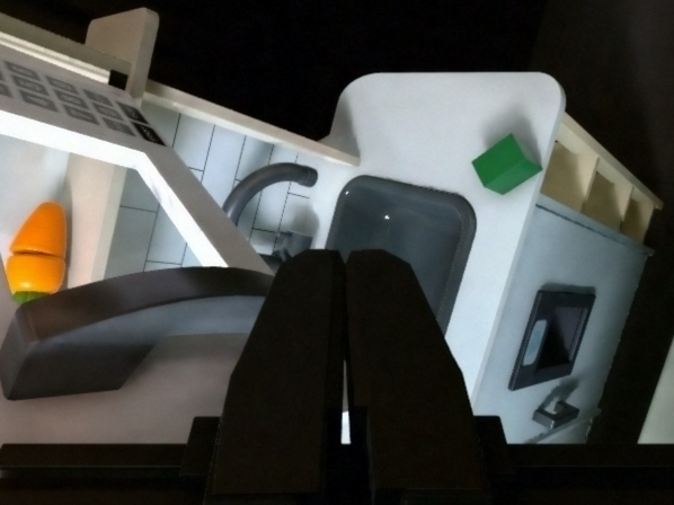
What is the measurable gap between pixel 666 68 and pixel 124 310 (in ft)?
3.26

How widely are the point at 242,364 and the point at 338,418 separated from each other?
0.051 feet

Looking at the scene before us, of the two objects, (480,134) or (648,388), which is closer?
(480,134)

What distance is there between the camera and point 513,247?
393 millimetres

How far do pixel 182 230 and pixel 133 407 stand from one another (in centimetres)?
11.4

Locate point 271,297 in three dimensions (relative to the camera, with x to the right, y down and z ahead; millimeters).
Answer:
(-11, 7, 79)

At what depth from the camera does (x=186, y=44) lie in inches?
46.56

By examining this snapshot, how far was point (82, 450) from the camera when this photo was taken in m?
0.07

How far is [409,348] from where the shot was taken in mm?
70

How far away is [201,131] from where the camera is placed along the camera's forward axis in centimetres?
46.1

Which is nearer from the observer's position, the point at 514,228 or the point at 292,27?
the point at 514,228

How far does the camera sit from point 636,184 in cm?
64.8

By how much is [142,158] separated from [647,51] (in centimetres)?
93.0

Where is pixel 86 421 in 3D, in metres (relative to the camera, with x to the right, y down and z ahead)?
(-0.051, 0.034, 0.097)

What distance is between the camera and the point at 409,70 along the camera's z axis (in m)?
1.19

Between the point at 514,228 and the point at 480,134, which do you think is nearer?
the point at 514,228

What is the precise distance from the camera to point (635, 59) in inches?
32.92

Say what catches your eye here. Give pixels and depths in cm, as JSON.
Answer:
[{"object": "green block", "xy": [521, 162], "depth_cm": 35.8}, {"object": "faucet", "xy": [281, 173], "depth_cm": 45.5}]
